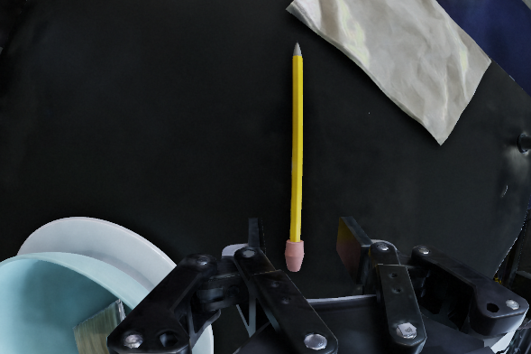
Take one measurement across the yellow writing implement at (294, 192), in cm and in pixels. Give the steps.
Actual size ≈ 15.5 cm
Edges: (294, 48), (294, 271)
Size in pixels = 271 - 48 = 223 px
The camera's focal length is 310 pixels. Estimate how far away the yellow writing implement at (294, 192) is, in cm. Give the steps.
Distance = focal length * actual size / size in pixels = 310 * 15.5 / 223 = 21.5 cm
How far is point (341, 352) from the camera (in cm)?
7.2
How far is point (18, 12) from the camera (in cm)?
29.9
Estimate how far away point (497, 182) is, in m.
0.221
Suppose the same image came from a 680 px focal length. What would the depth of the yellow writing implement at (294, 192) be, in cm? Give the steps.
Distance = focal length * actual size / size in pixels = 680 * 15.5 / 223 = 47.3 cm
